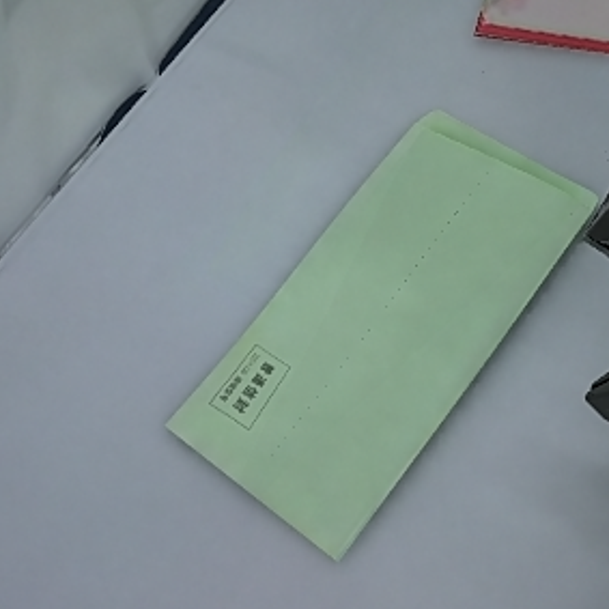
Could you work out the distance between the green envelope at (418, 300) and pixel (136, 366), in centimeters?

14.8

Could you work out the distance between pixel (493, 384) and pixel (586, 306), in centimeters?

6.3

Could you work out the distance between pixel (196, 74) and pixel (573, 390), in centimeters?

29.6

